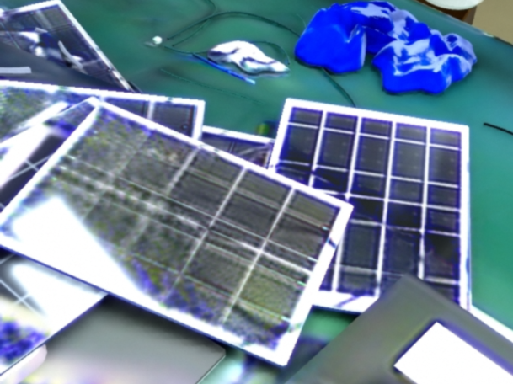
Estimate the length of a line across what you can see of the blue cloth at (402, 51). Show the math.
Physical size ≈ 18.2 cm
Edges: (311, 20), (468, 74)
Apparent size = √((468 - 311)² + (74 - 20)²) = 166 px
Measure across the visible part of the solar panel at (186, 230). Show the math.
Physical size ≈ 23.2 cm
Edges: (40, 168), (319, 287)
Apparent size = √((319 - 40)² + (287 - 168)²) = 303 px
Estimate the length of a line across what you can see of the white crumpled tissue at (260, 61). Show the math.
Physical size ≈ 9.2 cm
Edges: (213, 46), (291, 71)
Apparent size = √((291 - 213)² + (71 - 46)²) = 82 px
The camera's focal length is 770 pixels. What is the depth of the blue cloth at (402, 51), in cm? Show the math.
Distance = focal length × physical size / apparent size = 770 × 18.2 / 166 = 84.4 cm
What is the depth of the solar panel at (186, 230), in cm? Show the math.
Distance = focal length × physical size / apparent size = 770 × 23.2 / 303 = 59.0 cm
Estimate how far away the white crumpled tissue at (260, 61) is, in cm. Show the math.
Distance = focal length × physical size / apparent size = 770 × 9.2 / 82 = 86.4 cm
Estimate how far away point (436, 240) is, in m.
0.627
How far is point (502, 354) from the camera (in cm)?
54.8
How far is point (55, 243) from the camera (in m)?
0.547
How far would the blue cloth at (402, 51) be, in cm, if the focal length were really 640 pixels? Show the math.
Distance = focal length × physical size / apparent size = 640 × 18.2 / 166 = 70.2 cm
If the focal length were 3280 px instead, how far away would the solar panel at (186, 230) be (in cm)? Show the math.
Distance = focal length × physical size / apparent size = 3280 × 23.2 / 303 = 251.1 cm
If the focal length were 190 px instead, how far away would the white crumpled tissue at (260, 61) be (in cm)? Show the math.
Distance = focal length × physical size / apparent size = 190 × 9.2 / 82 = 21.3 cm
